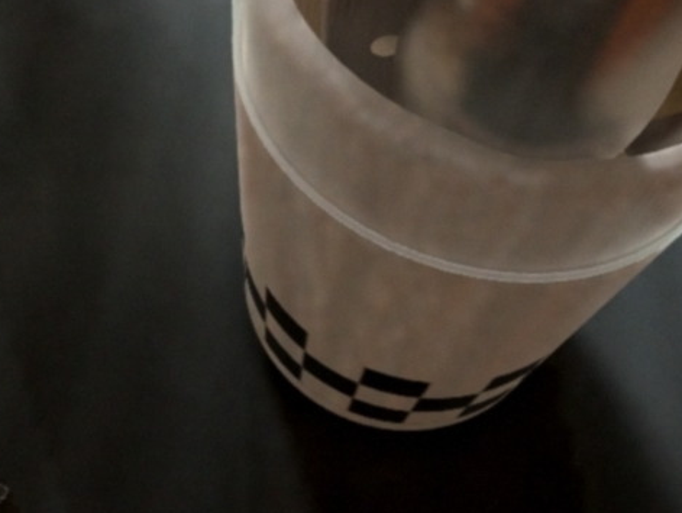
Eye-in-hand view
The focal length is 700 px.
**Let me check the distance from point (271, 193) to the white cutlery container at (391, 334). In centimetres, please. Roughly is fine. Number only.**
4

**Tell me the distance between the camera and point (252, 505). In centimetres, please. Roughly is fine. Number only.**
23

**how far away is the white cutlery container at (391, 334) from the camera in this shot
In centimetres, please. Roughly is fine. Number only.**
16

**Report the depth value at point (284, 242). In centimetres, please. Roughly is fine. Number only.**
15

**In this photo, does point (271, 193) lie less than 8.7cm from the point the shot was taken from?**
No.

**From where the camera sits, does point (391, 457) lie nearer than point (39, 48)?**
Yes.

